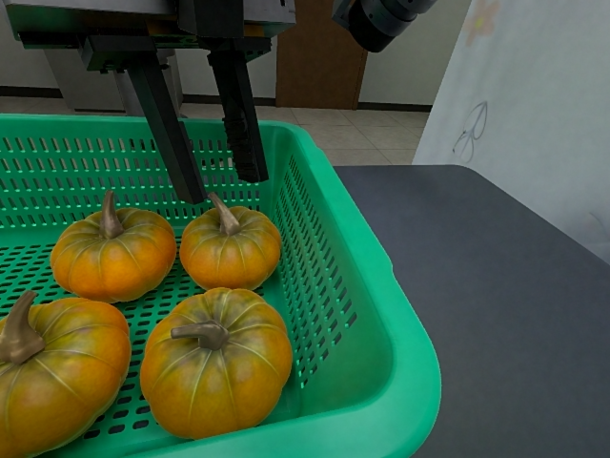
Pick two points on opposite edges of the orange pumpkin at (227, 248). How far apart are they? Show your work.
Actual size ≈ 7.6 cm
Edges: (184, 230), (274, 269)
Size in pixels = √((274 - 184)² + (269 - 230)²) = 98 px
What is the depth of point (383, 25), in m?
0.286
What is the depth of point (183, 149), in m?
0.155
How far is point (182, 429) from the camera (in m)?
0.126
